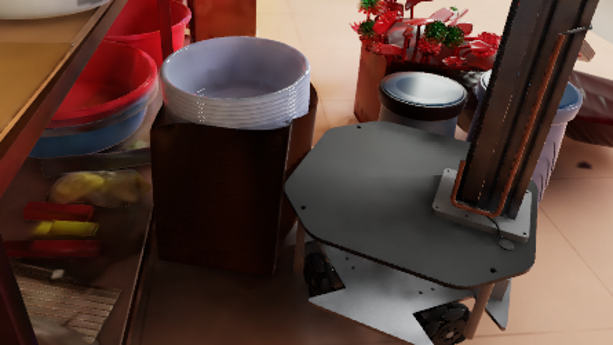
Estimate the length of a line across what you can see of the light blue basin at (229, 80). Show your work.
Real size ≈ 35.7 cm
Opposite edges: (159, 71), (309, 71)
Size in pixels = 309 − 159 = 150 px
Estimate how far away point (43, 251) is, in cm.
113.5
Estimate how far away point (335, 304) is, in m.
1.059
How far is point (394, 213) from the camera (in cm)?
103.4
